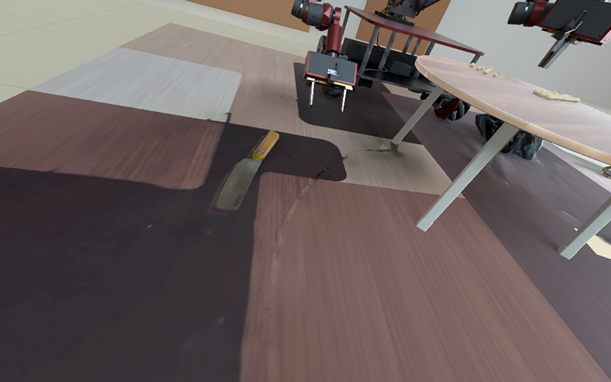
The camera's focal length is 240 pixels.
range to the knife at pixel (241, 169) = 591 mm
viewer distance to pixel (520, 6) = 820 mm
pixel (228, 188) depth (from camera) = 533 mm
